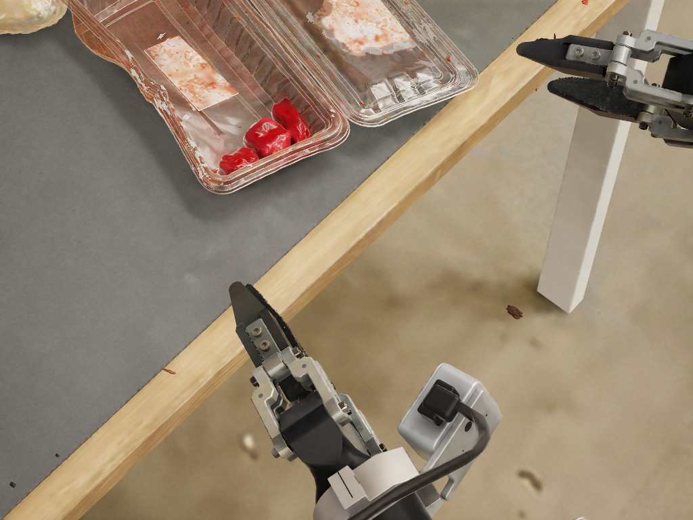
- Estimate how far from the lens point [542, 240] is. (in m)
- 1.881 m
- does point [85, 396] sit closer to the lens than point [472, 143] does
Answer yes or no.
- yes
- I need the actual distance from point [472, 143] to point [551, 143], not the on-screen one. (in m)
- 0.955 m
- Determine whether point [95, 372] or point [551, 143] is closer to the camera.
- point [95, 372]
